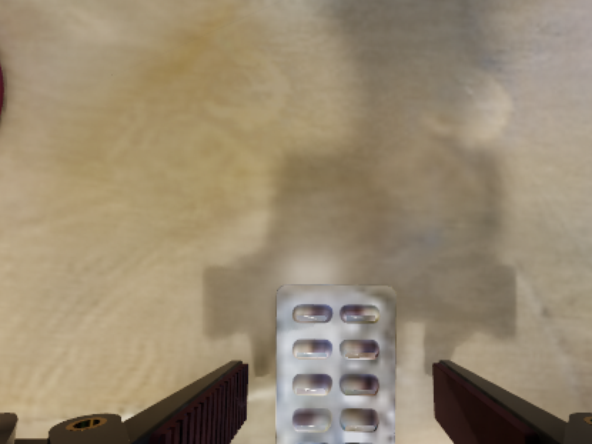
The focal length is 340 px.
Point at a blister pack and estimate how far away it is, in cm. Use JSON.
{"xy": [324, 409], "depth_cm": 16.6}
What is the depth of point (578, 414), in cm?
6.6
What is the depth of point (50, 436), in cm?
5.7
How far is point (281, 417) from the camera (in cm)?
16.7
